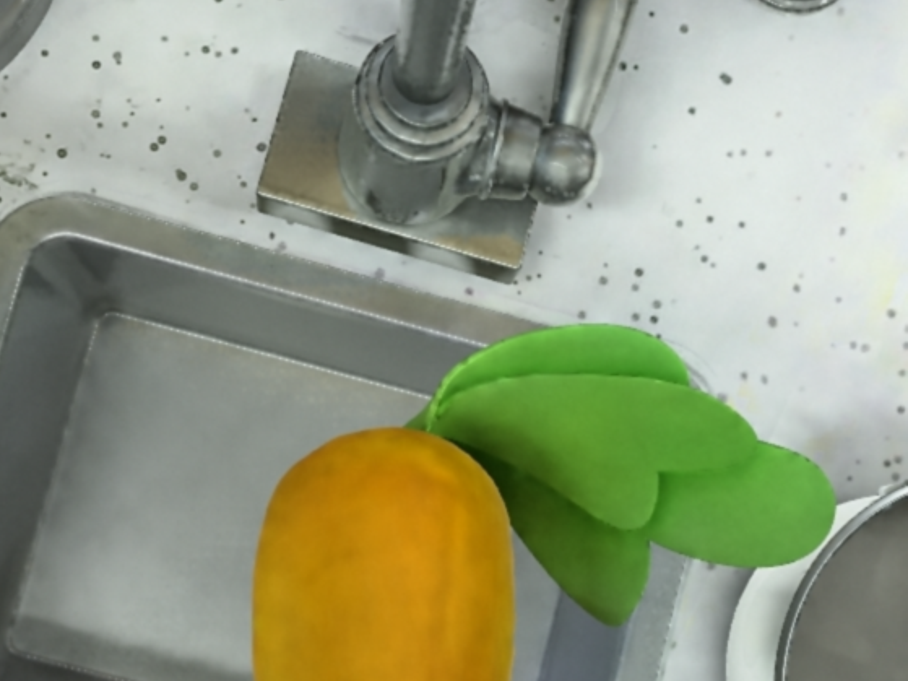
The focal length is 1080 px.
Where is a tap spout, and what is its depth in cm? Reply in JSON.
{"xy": [431, 36], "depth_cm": 25.5}
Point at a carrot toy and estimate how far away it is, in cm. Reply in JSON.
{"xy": [341, 542], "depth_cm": 14.1}
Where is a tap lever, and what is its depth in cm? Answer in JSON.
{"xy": [556, 171], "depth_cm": 31.8}
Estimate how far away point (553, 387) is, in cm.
16.1
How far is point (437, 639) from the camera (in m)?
0.136
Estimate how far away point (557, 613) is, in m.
0.425
